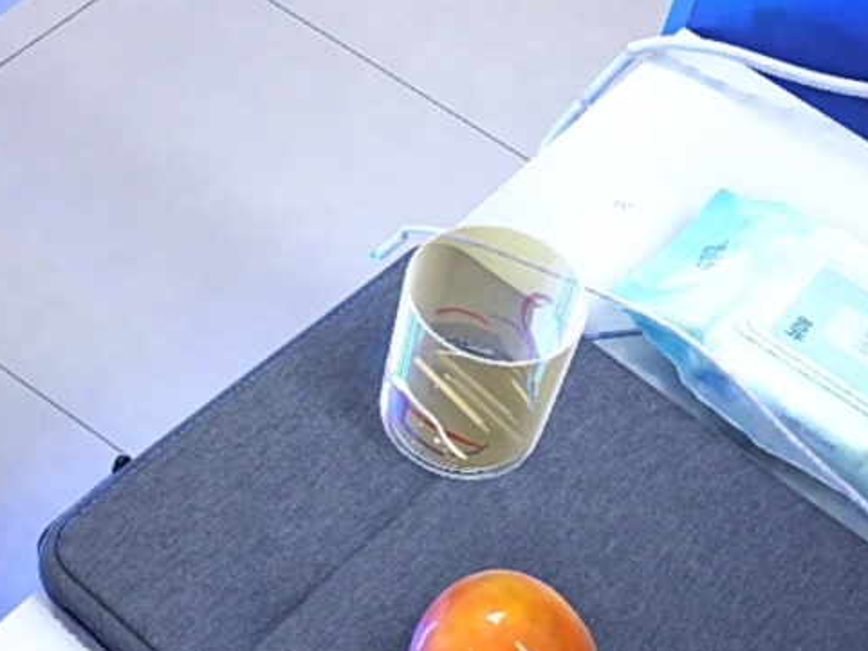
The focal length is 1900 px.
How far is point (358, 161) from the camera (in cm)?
203.4
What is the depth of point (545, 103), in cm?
214.5
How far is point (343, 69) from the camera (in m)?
2.118
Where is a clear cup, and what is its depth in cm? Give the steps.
Position in the image: (509, 332)
Edges: (455, 477), (511, 227)
Span in pixels = √((511 − 455)² + (477 − 227)²) = 256 px
Physical span ≈ 11.3 cm
Depth = focal length × physical span ÷ span in pixels = 1900 × 11.3 ÷ 256 = 83.9 cm
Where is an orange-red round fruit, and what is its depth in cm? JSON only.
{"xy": [506, 648], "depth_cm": 71.3}
